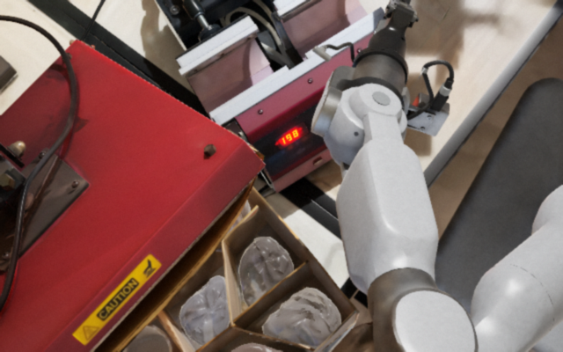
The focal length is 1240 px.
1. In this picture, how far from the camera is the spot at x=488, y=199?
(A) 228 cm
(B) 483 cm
A
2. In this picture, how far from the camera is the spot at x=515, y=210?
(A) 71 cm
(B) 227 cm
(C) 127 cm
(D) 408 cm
B
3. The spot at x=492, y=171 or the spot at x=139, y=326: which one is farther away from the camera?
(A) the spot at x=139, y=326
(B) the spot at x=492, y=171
B
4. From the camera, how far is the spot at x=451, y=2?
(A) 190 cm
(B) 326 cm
A
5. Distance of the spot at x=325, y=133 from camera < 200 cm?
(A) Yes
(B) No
A
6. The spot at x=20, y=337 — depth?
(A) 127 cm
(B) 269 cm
A
